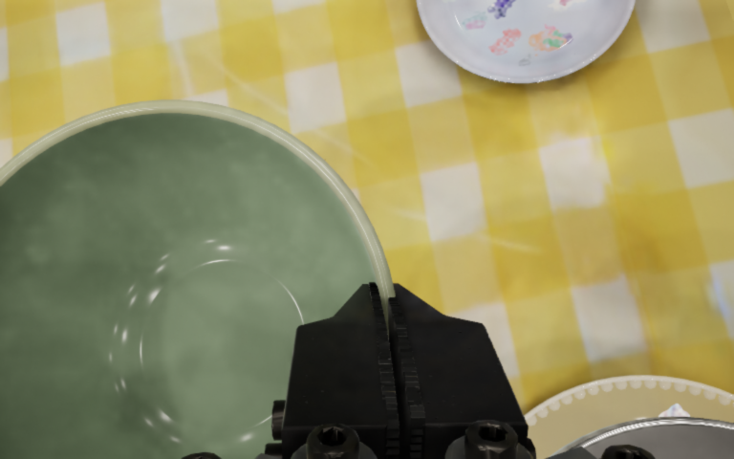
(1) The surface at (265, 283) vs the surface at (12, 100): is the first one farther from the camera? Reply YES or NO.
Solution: NO
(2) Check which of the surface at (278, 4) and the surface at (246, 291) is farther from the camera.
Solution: the surface at (278, 4)
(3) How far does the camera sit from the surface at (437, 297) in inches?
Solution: approx. 10.8 inches
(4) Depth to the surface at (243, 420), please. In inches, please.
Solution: approx. 6.3 inches
